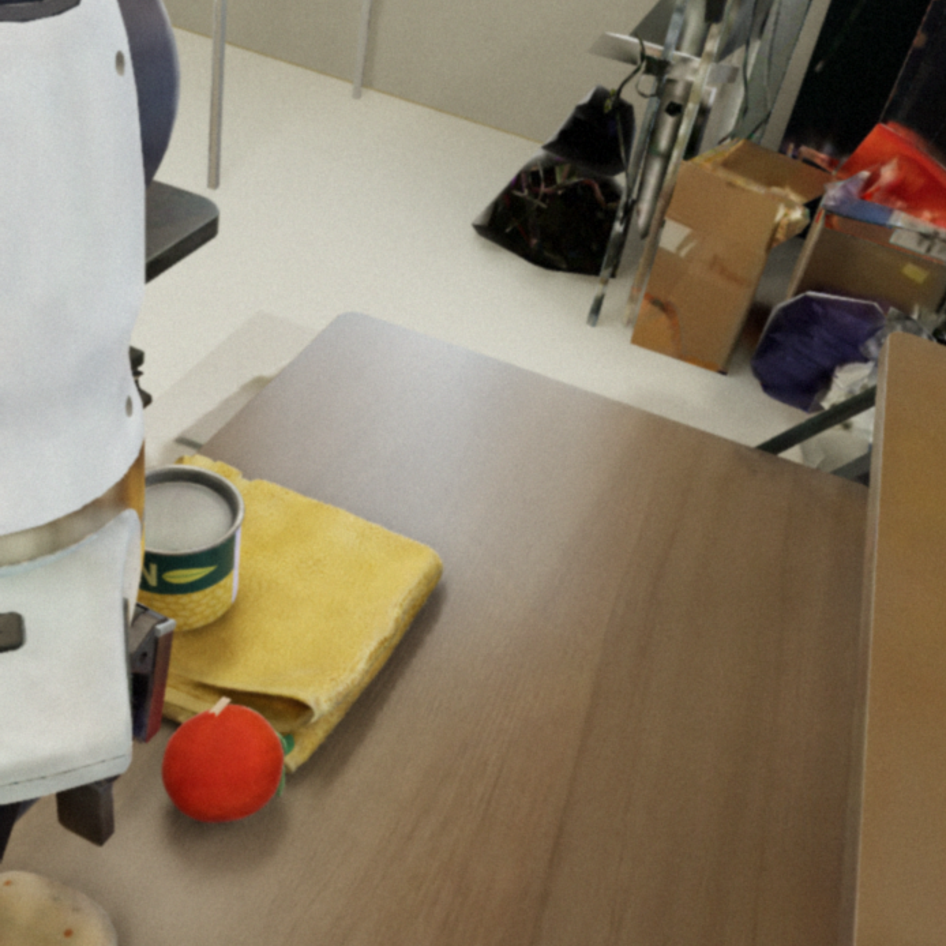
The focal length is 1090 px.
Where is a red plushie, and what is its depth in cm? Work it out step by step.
Position in the image: (225, 755)
Edge pixels: (170, 738), (280, 793)
Span in the image = √((280 - 170)² + (793 - 738)²) = 123 px
True span ≈ 5.7 cm
Distance = focal length × true span / span in the image = 1090 × 5.7 / 123 = 50.5 cm
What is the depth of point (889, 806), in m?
0.41
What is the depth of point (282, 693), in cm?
51.5
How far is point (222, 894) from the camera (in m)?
0.47
